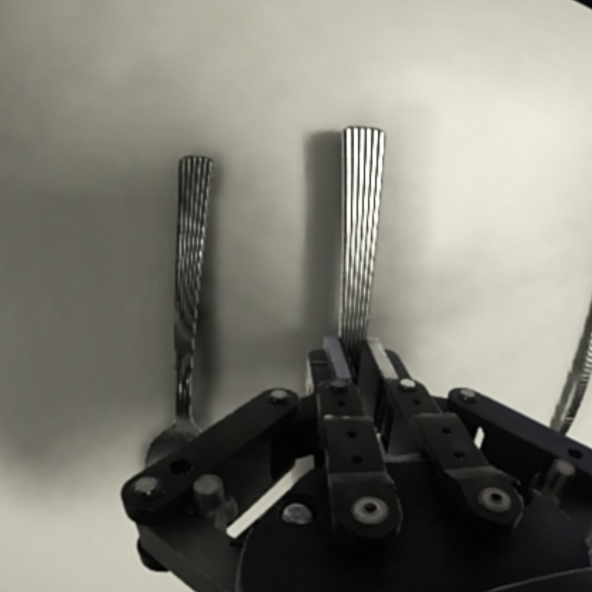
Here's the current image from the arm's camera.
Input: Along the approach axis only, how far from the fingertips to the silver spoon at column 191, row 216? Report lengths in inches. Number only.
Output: 0.5
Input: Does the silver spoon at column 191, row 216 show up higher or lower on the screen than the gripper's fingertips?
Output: higher
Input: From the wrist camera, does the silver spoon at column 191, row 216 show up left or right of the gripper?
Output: left
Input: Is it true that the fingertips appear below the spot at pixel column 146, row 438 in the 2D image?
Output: no
